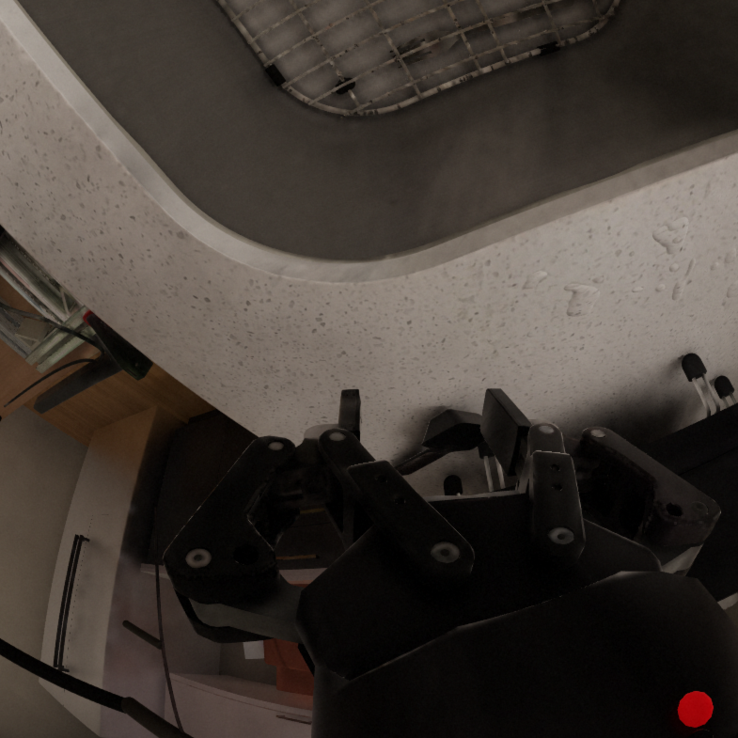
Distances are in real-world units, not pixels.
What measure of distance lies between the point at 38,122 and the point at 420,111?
30.3 centimetres

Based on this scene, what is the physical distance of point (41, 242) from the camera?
0.519ft

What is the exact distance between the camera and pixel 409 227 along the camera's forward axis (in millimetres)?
218

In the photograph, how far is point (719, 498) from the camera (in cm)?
18.6

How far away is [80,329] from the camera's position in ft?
1.36

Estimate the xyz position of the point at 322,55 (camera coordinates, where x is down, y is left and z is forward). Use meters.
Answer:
(-0.281, 0.041, 0.273)

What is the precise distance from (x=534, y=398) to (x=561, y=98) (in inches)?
9.26

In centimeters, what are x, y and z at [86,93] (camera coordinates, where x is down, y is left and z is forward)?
(-12.1, 13.0, 11.4)

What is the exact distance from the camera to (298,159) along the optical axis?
0.27m

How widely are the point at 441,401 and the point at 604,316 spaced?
0.427 ft

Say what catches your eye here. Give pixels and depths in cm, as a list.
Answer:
- metal sink grid (343,84): 27.7 cm

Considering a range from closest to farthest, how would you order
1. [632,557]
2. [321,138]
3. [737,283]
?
1. [632,557]
2. [737,283]
3. [321,138]

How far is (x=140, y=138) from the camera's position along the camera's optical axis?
5.75 inches

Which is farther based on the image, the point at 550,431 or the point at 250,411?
the point at 250,411

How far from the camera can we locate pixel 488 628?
0.125ft

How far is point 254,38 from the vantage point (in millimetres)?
238

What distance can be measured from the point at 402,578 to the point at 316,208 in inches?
8.91

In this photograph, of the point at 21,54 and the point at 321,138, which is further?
the point at 321,138
